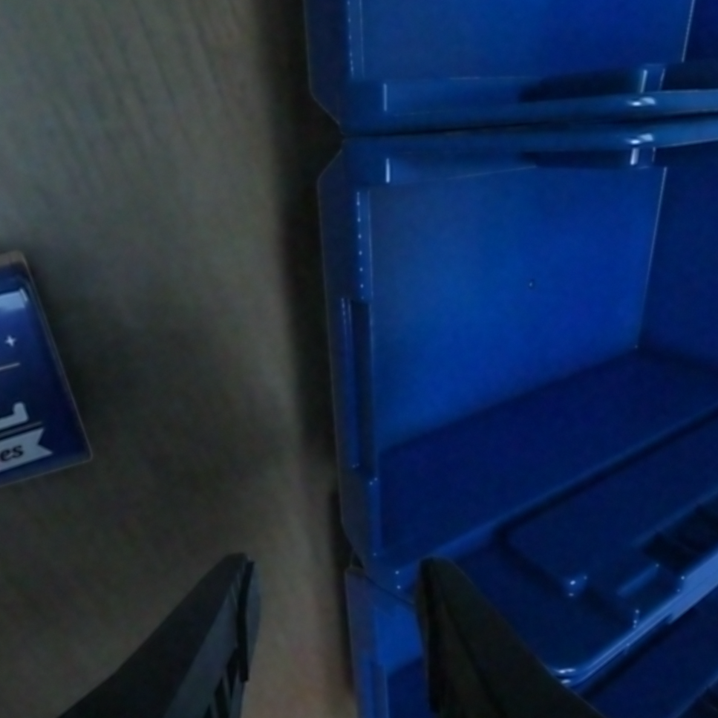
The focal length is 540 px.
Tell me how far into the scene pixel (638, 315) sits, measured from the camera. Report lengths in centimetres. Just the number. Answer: 22.7
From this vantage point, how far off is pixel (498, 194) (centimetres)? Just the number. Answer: 16.4
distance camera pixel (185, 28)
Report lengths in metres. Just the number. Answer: 0.109
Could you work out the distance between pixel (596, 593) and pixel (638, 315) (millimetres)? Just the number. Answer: 142
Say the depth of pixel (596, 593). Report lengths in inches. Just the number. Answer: 4.7
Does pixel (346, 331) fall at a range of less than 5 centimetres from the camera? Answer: no
